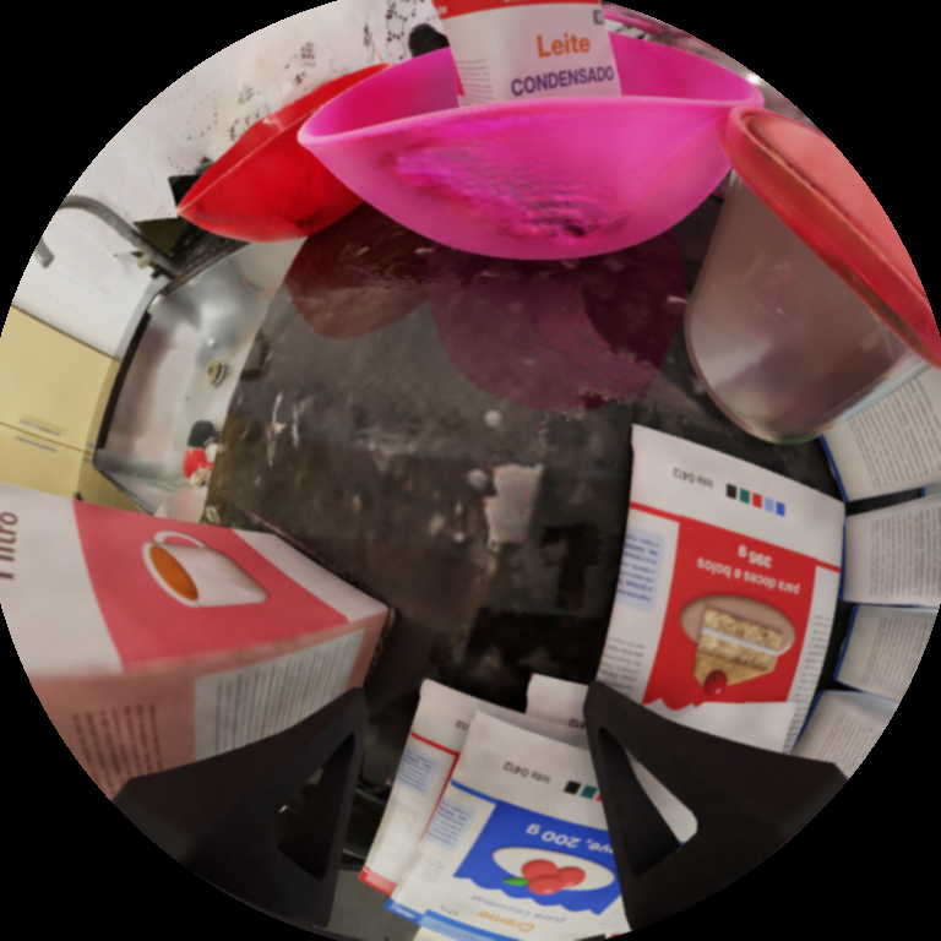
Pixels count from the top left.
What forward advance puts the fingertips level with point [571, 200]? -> Around 0.3 inches forward.
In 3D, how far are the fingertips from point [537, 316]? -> Approximately 5.8 inches.
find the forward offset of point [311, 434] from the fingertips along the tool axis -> I'd say 3.1 inches.
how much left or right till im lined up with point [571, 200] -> Looks like 1.1 inches right.
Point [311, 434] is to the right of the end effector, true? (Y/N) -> N.
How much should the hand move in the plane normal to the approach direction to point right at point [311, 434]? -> Shift 3.1 inches left and 3.1 inches up.
